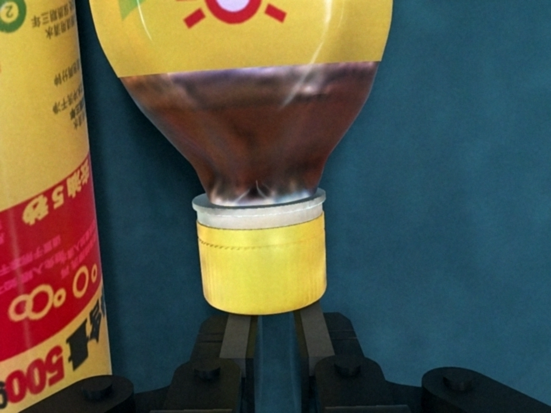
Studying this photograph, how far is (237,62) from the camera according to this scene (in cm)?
11.6

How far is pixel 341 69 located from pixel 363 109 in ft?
0.17

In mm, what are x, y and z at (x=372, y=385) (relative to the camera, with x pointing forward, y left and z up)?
(108, -17, -31)

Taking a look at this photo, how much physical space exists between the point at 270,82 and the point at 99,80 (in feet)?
0.23

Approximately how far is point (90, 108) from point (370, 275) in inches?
3.58

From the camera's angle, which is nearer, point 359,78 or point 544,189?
point 359,78

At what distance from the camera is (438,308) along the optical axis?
0.606ft

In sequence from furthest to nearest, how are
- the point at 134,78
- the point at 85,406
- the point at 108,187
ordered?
the point at 108,187 → the point at 134,78 → the point at 85,406

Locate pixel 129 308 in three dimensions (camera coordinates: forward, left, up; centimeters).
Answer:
(18.3, 4.2, -3.0)

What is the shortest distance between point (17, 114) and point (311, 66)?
0.195 ft

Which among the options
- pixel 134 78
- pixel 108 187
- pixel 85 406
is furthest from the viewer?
pixel 108 187

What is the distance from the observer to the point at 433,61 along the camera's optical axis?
171 mm

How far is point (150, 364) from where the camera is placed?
187 millimetres

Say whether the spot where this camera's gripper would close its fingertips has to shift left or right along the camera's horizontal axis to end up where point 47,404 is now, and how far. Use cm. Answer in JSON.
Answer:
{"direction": "left", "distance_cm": 3.8}

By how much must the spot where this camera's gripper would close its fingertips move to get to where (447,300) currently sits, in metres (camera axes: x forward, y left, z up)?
(0.032, -0.050, 0.005)

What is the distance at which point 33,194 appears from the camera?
131mm

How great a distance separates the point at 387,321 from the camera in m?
0.18

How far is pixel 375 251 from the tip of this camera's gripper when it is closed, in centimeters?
4.5

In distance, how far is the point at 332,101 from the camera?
0.415ft

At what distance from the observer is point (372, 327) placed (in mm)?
185

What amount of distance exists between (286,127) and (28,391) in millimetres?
78

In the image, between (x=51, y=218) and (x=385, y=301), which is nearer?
(x=51, y=218)

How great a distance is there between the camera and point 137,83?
0.410 ft

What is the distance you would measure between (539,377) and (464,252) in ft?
0.15

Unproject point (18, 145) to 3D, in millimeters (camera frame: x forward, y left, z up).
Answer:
(127, 52, 12)

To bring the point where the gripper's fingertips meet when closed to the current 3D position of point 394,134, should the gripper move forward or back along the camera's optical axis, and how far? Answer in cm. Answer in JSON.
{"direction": "forward", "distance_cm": 2.2}

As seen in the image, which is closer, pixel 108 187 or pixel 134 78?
pixel 134 78
